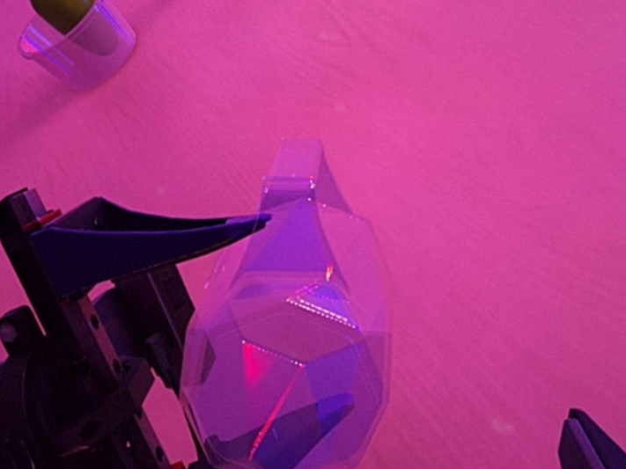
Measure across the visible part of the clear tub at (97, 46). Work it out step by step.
True span ≈ 10.0 cm
Opposite edges: (41, 66), (119, 13)
Span in pixels = √((119 - 41)² + (66 - 13)²) = 94 px
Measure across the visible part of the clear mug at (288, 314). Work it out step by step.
True span ≈ 6.6 cm
Opposite edges: (195, 310), (394, 320)
Span in pixels = √((394 - 195)² + (320 - 310)²) = 199 px
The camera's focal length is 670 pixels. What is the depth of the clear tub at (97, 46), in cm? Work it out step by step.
Distance from the camera = focal length · true span / span in pixels = 670 · 10.0 / 94 = 71.3 cm
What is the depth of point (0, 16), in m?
1.01
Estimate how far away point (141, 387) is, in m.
0.26
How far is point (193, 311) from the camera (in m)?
0.35
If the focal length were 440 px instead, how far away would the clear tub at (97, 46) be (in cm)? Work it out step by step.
Distance from the camera = focal length · true span / span in pixels = 440 · 10.0 / 94 = 46.8 cm
